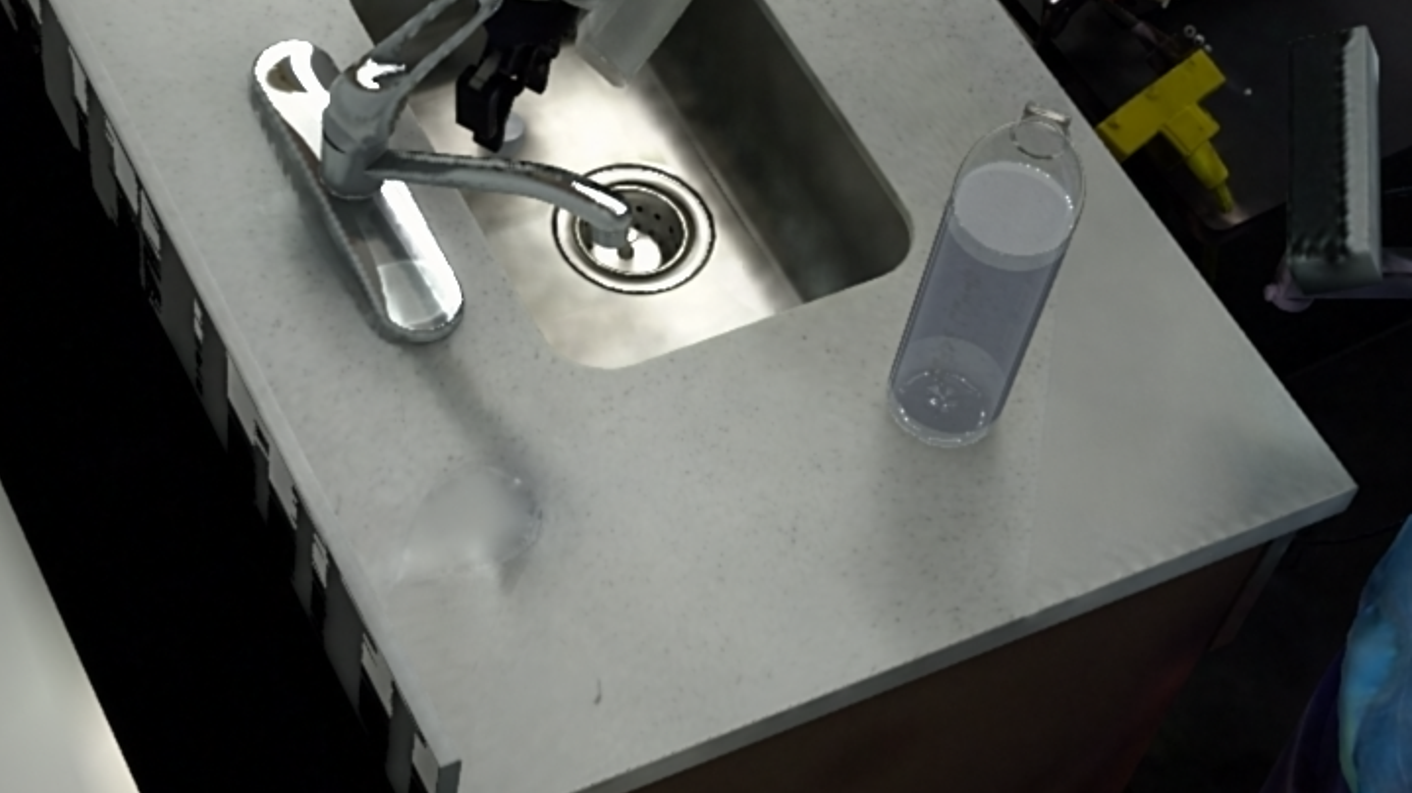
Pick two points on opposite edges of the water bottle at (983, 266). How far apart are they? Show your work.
Actual size ≈ 7.1 cm
Edge pixels: (932, 247), (1049, 292)
Apparent size = √((1049 - 932)² + (292 - 247)²) = 125 px
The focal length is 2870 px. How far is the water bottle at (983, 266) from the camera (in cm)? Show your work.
Depth = focal length · actual size / apparent size = 2870 · 7.1 / 125 = 163.0 cm
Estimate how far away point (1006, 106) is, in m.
1.926
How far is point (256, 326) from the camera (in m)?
1.794
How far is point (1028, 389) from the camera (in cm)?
179.7
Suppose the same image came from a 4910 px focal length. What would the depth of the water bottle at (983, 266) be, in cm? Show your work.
Depth = focal length · actual size / apparent size = 4910 · 7.1 / 125 = 278.9 cm
